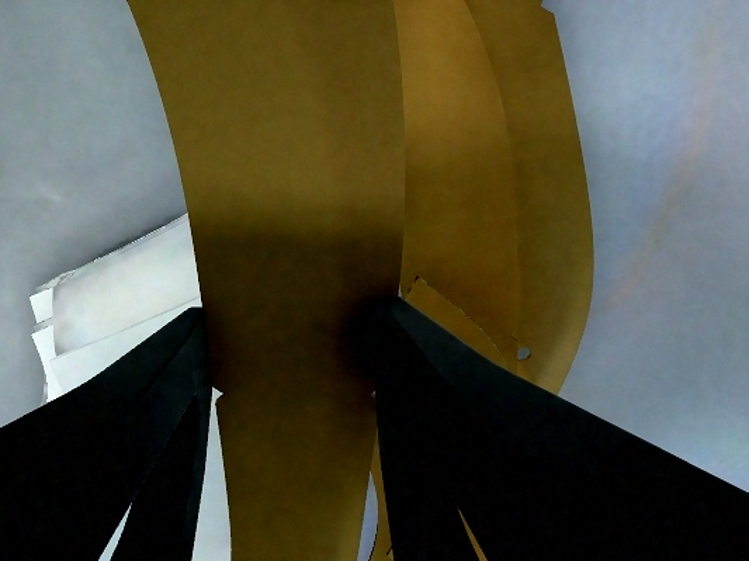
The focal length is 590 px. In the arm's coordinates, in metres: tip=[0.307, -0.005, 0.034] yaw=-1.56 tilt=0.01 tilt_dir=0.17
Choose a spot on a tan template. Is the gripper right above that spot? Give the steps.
Tan template: at (561, 186)
Where the gripper would land: (294, 208)
Offset right in the image ≈ 0.060 m
Offset up in the image ≈ 0.006 m
Image right, in the arm's axes = (cos(yaw), sin(yaw)) = (cos(-1.56), sin(-1.56)) = (0.011, -1.000)
Image up, in the arm's axes = (-sin(yaw), cos(yaw)) = (1.000, 0.011)
Move = offset right · image right + offset up · image up = 0.060 · (0.011, -1.000) + 0.006 · (1.000, 0.011) = (0.007, -0.060) m
New position = tip + move = (0.307, -0.005) + (0.007, -0.060) = (0.314, -0.065) m
Distance to move = √(0.007² + (-0.060)²) = 0.060 m
Lined up (within 0.02 m)? 0.060 ≥ 0.02, so no
